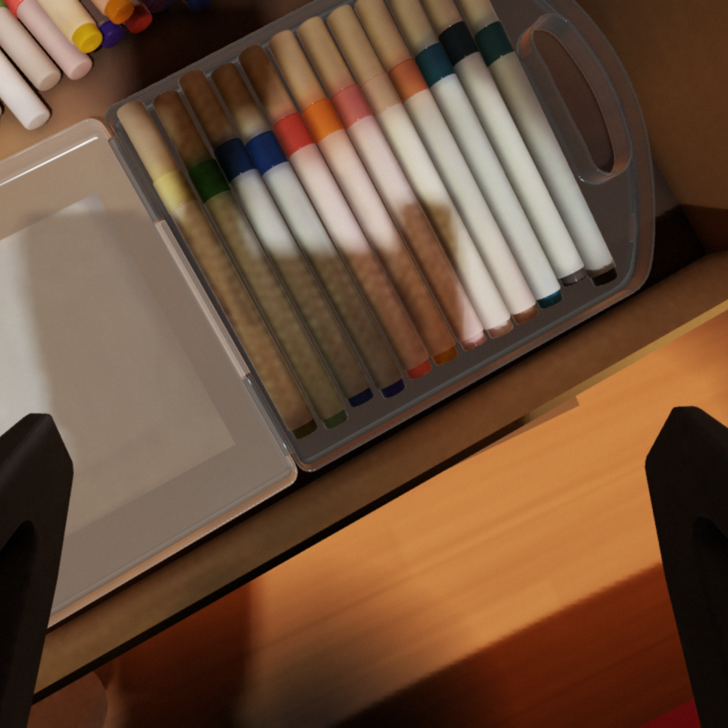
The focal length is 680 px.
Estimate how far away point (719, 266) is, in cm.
23.5
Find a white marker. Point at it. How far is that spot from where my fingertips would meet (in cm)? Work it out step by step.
Where the fingertips would meet: at (355, 437), depth ≈ 10.2 cm
White marker: at (280, 118), depth ≈ 23.1 cm
Ahead = object depth - fingertip depth = 23.1 - 10.2 = 12.9 cm
Right of the fingertips ≈ -2.1 cm
Down from the fingertips ≈ -9.4 cm
Total distance = sqrt(ahead^2 + right^2 + down^2) = sqrt(12.9^2 + (-2.1)^2 + (-9.4)^2) = 16.1 cm
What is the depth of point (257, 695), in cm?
71.4
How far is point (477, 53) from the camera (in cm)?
23.8
